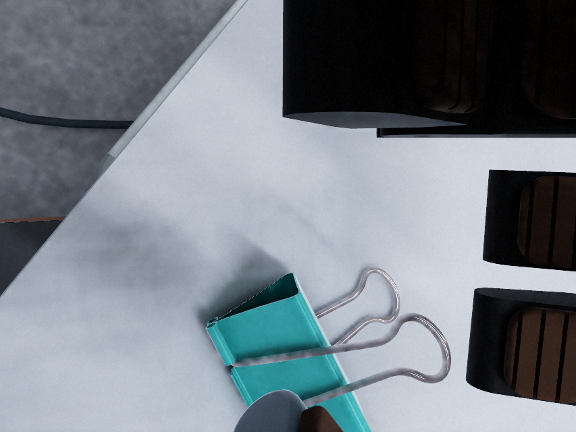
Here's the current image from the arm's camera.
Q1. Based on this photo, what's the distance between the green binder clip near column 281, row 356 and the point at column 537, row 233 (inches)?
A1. 2.5 inches

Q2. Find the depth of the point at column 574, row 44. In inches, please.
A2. 2.3 inches

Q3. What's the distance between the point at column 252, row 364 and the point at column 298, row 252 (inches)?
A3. 1.3 inches

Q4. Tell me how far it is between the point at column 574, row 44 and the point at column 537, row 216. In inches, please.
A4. 2.1 inches

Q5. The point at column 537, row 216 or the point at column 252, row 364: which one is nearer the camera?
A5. the point at column 537, row 216

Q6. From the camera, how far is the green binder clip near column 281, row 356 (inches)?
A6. 5.1 inches

